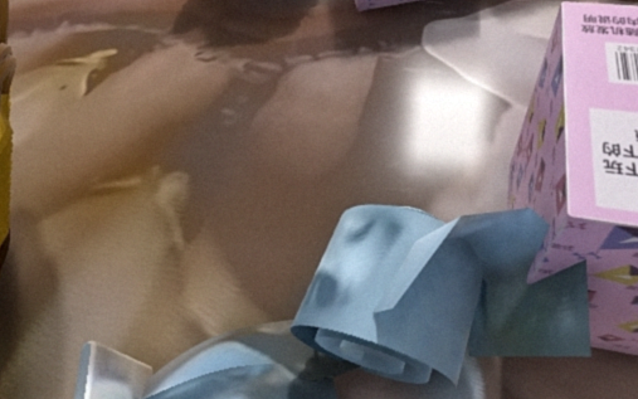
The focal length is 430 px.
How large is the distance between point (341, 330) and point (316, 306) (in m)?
0.01

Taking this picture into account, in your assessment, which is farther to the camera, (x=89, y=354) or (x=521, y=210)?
(x=89, y=354)

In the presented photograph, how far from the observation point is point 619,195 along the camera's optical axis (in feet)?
0.24

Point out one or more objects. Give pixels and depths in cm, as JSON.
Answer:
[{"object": "pink toy box", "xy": [626, 168], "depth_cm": 7.6}]

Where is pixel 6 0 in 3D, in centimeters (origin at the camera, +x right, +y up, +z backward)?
(-7.7, 5.0, -12.0)

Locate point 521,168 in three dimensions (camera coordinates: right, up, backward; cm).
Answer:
(6.7, 1.0, -13.2)

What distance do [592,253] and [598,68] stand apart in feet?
0.14

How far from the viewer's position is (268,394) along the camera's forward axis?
117 mm

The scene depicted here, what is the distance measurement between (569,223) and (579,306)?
0.86 inches

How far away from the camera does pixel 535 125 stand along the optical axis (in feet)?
0.39

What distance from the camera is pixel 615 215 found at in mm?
71

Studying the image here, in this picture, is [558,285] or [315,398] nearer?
[558,285]

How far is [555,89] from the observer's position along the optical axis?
3.85 inches

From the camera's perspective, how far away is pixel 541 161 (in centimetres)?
10.2

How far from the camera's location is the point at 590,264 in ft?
0.28

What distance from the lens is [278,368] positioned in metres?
0.13

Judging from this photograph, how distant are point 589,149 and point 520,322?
0.05 m
